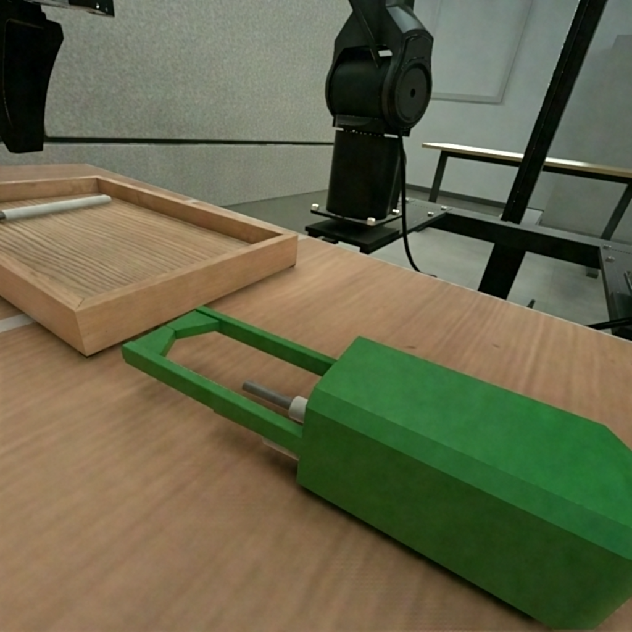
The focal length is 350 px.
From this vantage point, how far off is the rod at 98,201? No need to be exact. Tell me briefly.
Roughly 33 cm from the viewpoint.

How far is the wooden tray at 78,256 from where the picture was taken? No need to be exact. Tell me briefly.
Around 23 cm.

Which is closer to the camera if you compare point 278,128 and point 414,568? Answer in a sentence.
It's point 414,568.

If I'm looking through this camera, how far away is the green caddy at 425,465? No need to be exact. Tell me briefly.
Somewhere near 8 cm.

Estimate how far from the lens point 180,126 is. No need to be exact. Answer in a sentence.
It's 67 cm away.

